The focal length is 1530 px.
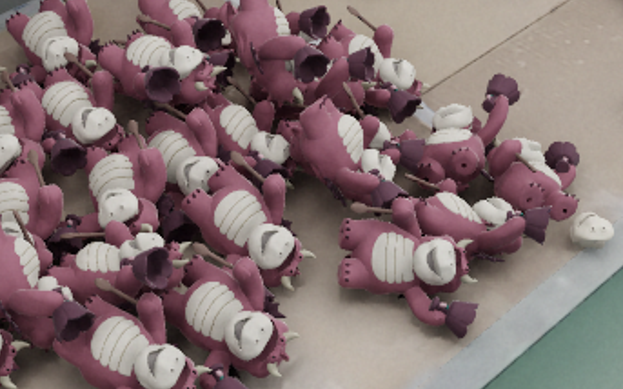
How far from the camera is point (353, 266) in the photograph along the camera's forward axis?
86.9 centimetres

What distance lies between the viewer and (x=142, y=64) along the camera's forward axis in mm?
933

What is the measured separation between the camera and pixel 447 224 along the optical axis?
89.8cm

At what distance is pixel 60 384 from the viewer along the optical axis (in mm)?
798

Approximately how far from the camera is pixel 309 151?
0.907 metres
